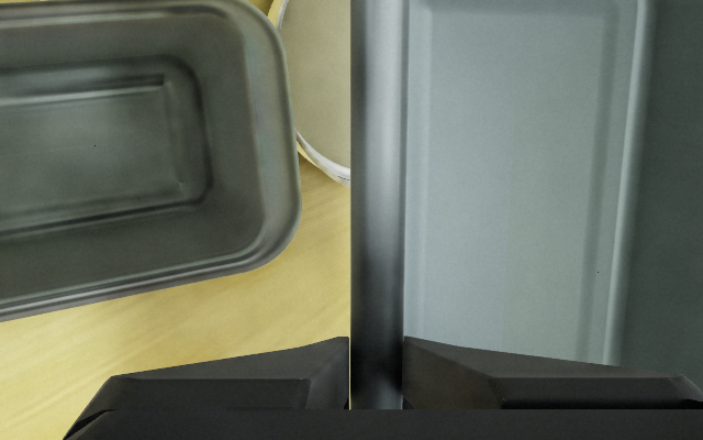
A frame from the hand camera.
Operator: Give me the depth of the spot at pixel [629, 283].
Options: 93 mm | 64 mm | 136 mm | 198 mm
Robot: 198 mm
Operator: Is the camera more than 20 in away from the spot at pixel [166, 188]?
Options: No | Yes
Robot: No
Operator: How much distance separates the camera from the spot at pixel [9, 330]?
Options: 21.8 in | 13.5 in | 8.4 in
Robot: 13.5 in
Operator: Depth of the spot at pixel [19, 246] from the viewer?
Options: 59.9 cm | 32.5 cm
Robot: 32.5 cm
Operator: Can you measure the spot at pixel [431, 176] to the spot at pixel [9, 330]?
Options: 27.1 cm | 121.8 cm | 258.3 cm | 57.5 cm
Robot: 27.1 cm
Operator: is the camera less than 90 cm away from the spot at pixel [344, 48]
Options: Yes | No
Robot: Yes
